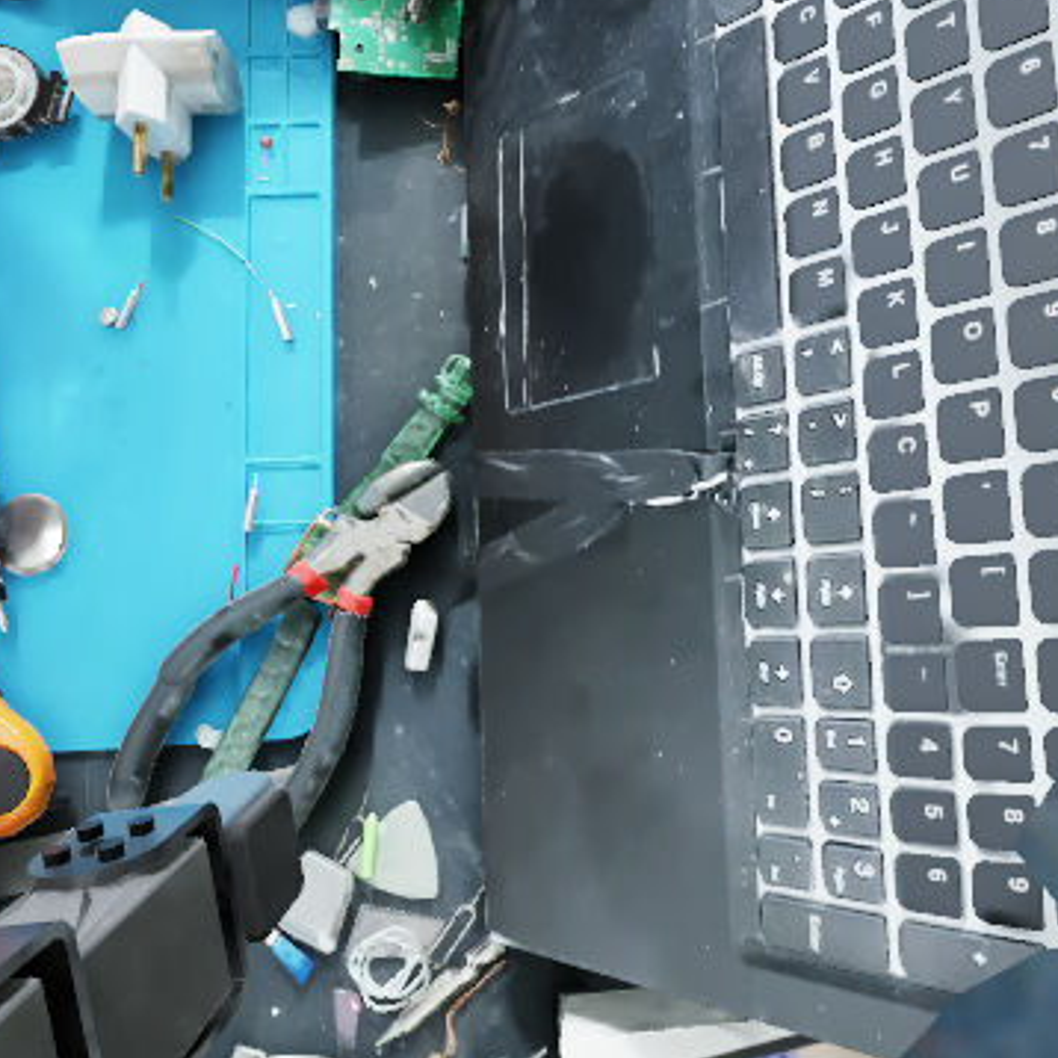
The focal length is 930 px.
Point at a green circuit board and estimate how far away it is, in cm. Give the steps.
Position in the image: (362, 39)
Edge pixels: (316, 23), (460, 34)
Apparent size = √((460 − 316)² + (34 − 23)²) = 144 px
Real size ≈ 5.2 cm
Distance from the camera = focal length × real size / apparent size = 930 × 5.2 / 144 = 33.6 cm
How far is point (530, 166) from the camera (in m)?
0.318
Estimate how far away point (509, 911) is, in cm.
30.6
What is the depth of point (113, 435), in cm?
34.1
